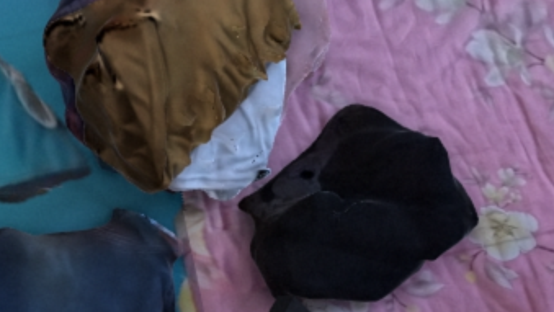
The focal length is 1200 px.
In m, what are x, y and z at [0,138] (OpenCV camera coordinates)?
(-0.344, -0.023, 1.483)

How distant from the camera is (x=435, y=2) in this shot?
1642 millimetres

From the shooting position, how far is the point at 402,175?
4.725ft

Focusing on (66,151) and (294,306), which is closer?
(294,306)

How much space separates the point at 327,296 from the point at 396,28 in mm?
424

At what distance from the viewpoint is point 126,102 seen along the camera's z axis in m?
1.300

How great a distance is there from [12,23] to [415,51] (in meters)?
0.531

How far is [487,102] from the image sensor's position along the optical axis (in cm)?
157.5

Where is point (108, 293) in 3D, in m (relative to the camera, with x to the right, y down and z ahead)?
(-0.190, 0.155, 1.345)

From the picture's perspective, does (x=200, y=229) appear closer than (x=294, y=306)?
No

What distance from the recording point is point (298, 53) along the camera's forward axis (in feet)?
4.750

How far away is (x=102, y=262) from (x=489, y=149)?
513 mm

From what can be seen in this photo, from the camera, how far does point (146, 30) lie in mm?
1303

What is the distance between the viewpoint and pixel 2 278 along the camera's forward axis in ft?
4.394

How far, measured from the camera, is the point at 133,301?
133.9cm

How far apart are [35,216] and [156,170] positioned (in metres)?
0.209

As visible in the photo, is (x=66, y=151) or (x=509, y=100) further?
(x=509, y=100)

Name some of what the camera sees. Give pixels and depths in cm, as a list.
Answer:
- black garment [388,211]: 141.1 cm
- olive-brown garment [167,77]: 130.8 cm
